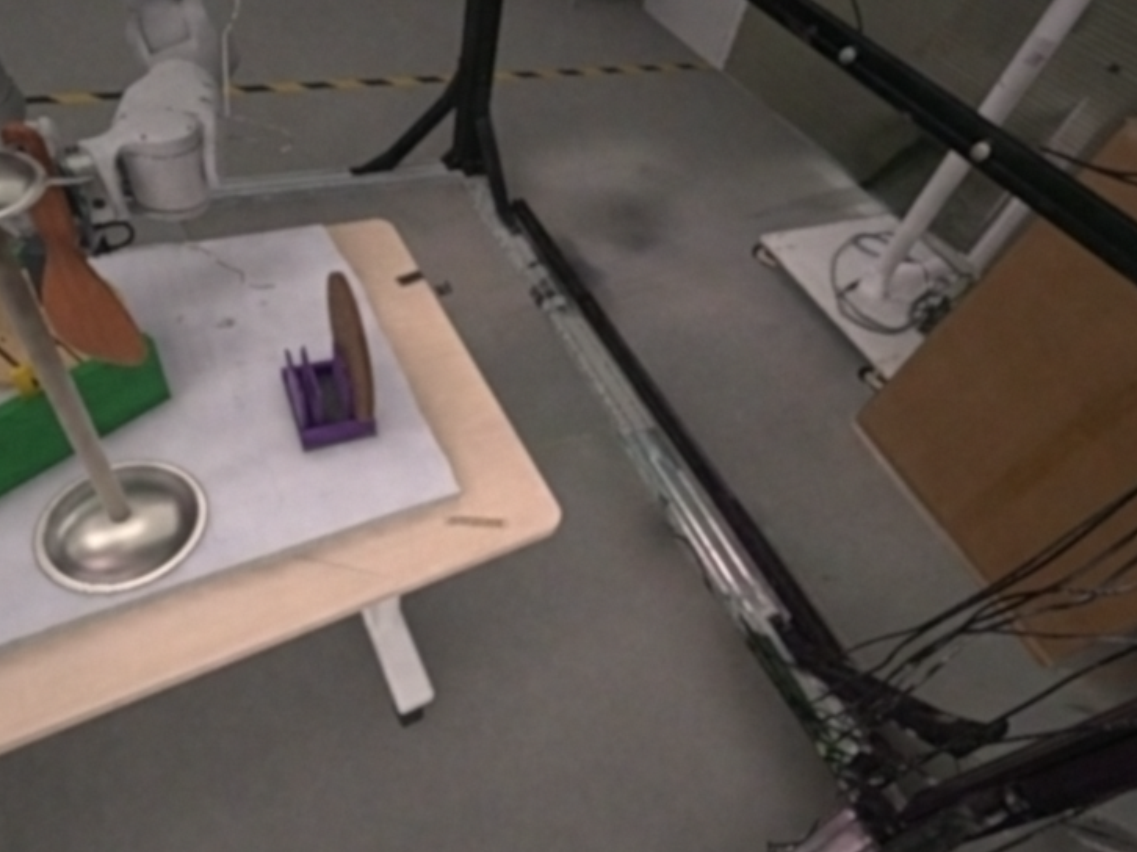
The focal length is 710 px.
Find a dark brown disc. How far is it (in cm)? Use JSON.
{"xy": [340, 293], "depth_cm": 75.1}
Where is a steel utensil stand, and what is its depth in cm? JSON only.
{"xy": [90, 539], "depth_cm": 67.7}
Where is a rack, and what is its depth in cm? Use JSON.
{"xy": [318, 418], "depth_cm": 80.3}
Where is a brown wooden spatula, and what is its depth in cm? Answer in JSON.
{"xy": [71, 298], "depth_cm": 56.1}
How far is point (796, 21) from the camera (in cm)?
108.6
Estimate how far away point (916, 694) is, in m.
1.463
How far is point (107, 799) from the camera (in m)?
1.080
